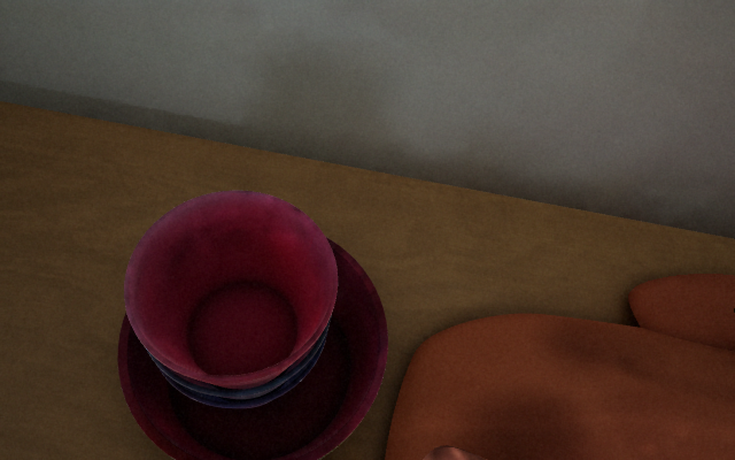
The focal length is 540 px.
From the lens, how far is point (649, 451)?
0.220m

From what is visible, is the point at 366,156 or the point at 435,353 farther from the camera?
the point at 366,156

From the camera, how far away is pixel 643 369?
254 millimetres

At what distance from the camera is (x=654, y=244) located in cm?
36.5

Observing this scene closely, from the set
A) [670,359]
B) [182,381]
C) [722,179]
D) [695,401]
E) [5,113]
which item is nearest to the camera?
[182,381]

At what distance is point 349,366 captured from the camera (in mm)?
284

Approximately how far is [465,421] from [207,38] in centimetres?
25.3

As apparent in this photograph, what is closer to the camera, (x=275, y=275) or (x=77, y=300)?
(x=275, y=275)

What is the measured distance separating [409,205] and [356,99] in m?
0.076

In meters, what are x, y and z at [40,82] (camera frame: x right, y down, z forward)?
(-0.220, -0.099, 0.362)

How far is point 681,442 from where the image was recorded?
22.1 cm

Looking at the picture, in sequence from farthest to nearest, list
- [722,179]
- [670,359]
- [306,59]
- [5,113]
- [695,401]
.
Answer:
1. [722,179]
2. [5,113]
3. [306,59]
4. [670,359]
5. [695,401]

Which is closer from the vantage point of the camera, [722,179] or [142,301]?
[142,301]

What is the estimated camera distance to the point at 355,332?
278 millimetres

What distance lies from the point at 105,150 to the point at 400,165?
0.197 meters

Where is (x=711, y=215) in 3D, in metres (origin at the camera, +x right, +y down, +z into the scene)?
(0.255, -0.011, 0.399)

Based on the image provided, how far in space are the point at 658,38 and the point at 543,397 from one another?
192 mm

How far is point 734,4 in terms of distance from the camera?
258 mm

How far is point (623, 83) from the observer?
30.6 cm

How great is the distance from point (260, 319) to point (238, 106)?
0.170 meters

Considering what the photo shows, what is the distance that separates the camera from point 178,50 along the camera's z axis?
324 mm

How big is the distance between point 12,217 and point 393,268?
0.222 m

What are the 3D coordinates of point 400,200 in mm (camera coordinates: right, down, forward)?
(21, -19, 353)
